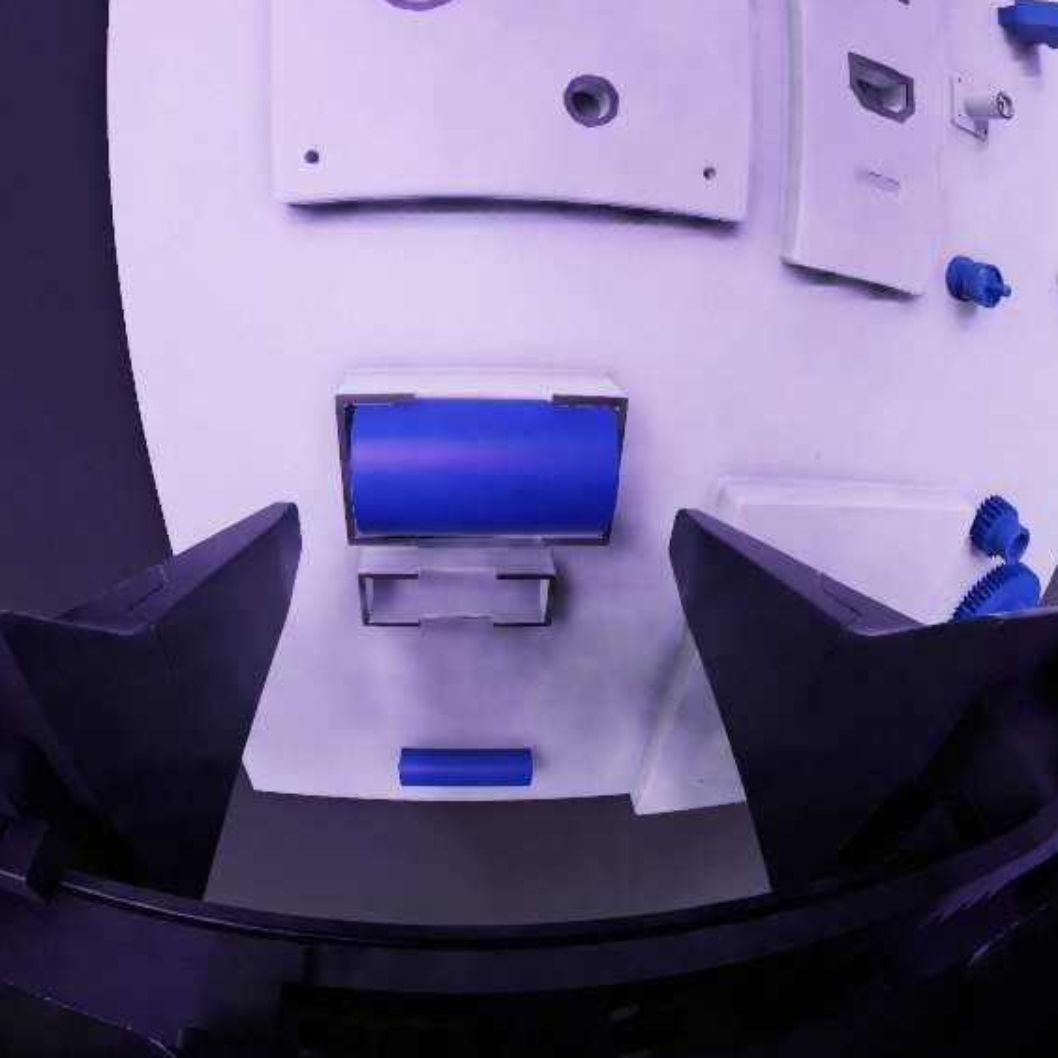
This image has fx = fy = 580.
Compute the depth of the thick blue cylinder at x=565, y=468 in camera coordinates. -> 12 centimetres.
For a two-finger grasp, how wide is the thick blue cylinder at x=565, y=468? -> 3 centimetres.
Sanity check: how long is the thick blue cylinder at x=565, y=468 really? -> 6 centimetres.
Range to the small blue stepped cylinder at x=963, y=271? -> 11 centimetres.
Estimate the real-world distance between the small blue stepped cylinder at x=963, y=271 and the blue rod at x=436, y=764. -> 24 centimetres.
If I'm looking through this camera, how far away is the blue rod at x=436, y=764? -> 20 centimetres.
